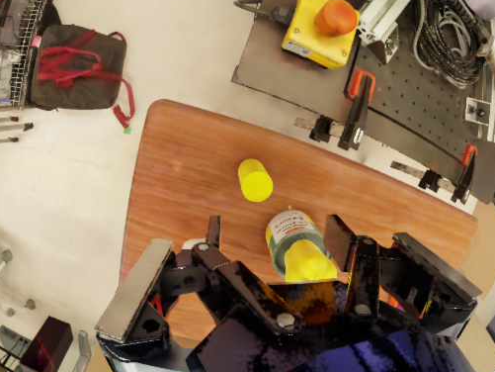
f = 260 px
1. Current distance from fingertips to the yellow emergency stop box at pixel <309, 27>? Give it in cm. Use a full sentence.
The straight-line distance between the gripper tips and the yellow emergency stop box at pixel <309, 27> is 21.5 centimeters.
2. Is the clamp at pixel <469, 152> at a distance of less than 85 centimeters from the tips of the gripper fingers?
yes
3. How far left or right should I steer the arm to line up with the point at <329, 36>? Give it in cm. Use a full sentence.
Relative to the jaws, the side-to-side position of the point at <329, 36> is 7.3 centimeters right.
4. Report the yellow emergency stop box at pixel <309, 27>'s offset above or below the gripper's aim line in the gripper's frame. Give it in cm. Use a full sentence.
The TCP, moving up or down in the gripper's frame to center on the yellow emergency stop box at pixel <309, 27>, needs to go 16.8 centimeters up.
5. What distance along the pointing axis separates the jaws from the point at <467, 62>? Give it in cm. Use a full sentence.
The axial distance from the jaws to the point at <467, 62> is 14.0 centimeters.
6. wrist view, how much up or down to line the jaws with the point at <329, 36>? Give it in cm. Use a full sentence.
In gripper coordinates, the vertical delta from the gripper's pointing axis to the point at <329, 36> is 15.4 centimeters up.
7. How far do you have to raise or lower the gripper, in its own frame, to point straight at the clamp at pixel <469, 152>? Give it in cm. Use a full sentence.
For the arm to point straight at the clamp at pixel <469, 152>, its up/down shift in the end effector's frame is 3.7 centimeters up.
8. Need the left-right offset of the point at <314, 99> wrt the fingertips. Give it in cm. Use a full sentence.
Measured left/right from the fingertips, the point at <314, 99> sits 8.3 centimeters right.
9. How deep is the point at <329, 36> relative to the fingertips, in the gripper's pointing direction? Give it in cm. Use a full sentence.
Depth-wise, along the approach, the point at <329, 36> lies in front of the fingers by 10.1 centimeters.
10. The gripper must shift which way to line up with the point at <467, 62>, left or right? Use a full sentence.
The side of the gripper that the point at <467, 62> is on is the right.
